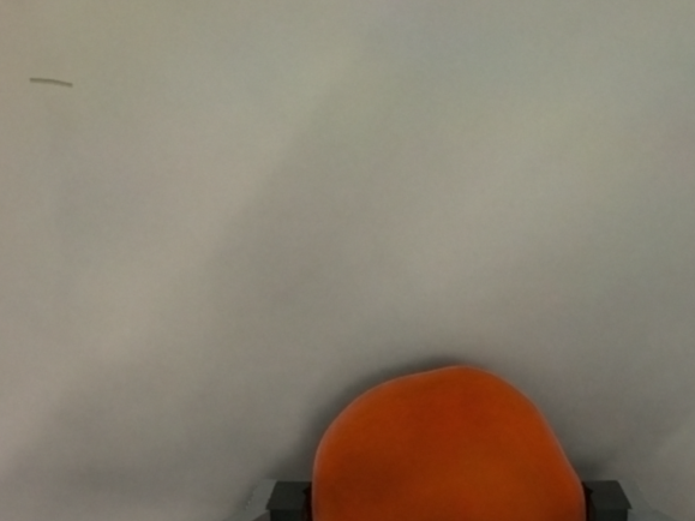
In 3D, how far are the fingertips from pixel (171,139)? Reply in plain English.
Approximately 128mm.

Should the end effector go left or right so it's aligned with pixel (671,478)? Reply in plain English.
For pixel (671,478), it's right.

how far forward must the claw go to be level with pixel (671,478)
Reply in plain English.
14mm forward.

